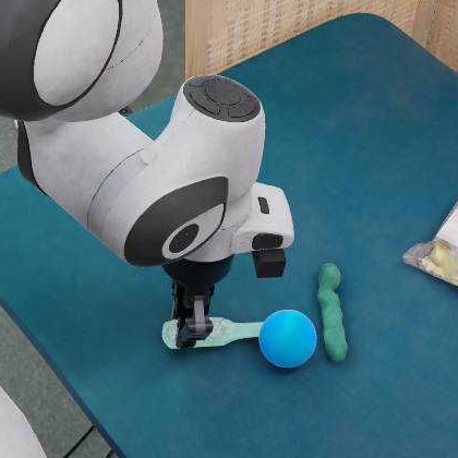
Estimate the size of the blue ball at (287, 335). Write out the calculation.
True span ≈ 6.1 cm
Endpoints: (287, 309), (287, 367)
Span in pixels = 367 − 309 = 58 px
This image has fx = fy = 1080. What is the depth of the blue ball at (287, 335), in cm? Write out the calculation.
Distance = focal length × true span / span in pixels = 1080 × 6.1 / 58 = 113.6 cm
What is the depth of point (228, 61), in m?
1.51
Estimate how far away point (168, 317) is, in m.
1.21
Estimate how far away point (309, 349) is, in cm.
114.5
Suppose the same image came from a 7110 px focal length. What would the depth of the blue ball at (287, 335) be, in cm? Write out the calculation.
Distance = focal length × true span / span in pixels = 7110 × 6.1 / 58 = 747.8 cm
